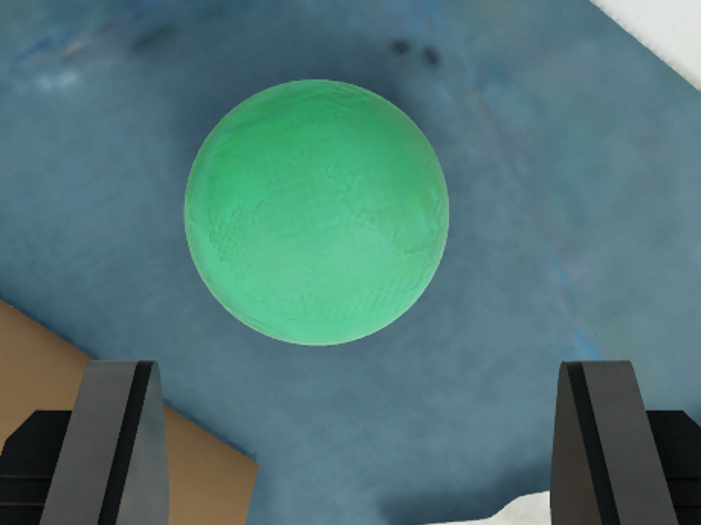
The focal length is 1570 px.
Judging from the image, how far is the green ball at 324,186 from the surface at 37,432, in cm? 19.4 centimetres
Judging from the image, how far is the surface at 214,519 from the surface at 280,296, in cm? 7.5 centimetres
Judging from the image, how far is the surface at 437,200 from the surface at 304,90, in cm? 3.9 centimetres
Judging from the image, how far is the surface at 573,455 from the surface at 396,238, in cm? 19.9 centimetres
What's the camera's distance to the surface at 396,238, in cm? 34.9 centimetres
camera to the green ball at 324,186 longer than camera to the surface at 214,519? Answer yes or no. no
